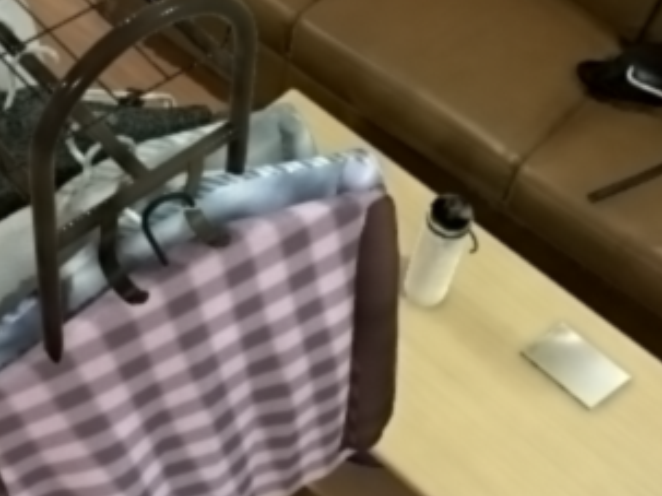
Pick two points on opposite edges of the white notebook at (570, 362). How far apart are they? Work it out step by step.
Actual size ≈ 14.5 cm
Edge pixels: (541, 338), (609, 393)
Size in the image = √((609 − 541)² + (393 − 338)²) = 87 px
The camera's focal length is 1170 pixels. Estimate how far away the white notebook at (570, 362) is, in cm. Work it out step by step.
Distance = focal length × actual size ÷ size in the image = 1170 × 14.5 ÷ 87 = 195.0 cm
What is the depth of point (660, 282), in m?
2.242
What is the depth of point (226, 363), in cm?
127.3
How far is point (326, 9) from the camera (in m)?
2.576
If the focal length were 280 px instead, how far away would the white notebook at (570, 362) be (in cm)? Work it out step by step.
Distance = focal length × actual size ÷ size in the image = 280 × 14.5 ÷ 87 = 46.7 cm
